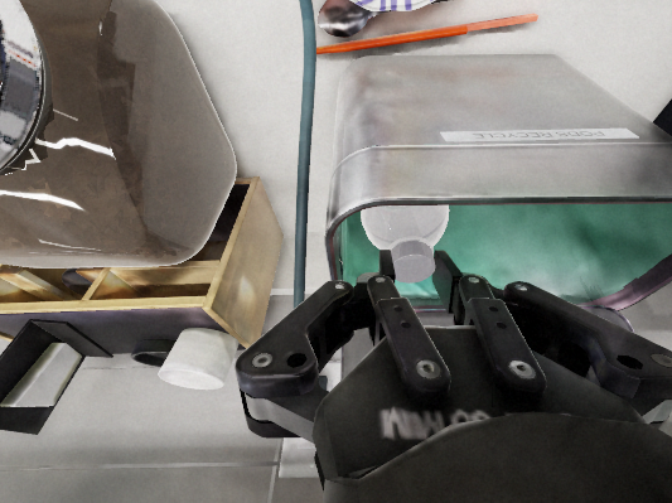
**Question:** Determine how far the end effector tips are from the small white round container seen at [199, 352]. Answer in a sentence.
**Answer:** That's about 23.2 cm.

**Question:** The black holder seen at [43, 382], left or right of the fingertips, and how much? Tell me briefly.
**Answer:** Looks like 35.0 cm to the left.

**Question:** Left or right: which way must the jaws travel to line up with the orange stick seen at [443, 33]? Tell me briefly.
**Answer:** Confirmed: right.

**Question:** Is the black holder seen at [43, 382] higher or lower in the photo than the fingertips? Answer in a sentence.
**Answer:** The black holder seen at [43, 382] is lower in the photo.

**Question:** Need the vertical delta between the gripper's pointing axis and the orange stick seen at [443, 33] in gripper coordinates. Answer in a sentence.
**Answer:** Jog 15.8 cm up.

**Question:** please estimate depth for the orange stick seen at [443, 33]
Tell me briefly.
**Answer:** 23.9 cm, roughly.

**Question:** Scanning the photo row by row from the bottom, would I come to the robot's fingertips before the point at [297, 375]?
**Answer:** No.

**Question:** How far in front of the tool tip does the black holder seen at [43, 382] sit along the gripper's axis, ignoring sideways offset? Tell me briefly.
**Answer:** 4.8 cm more.

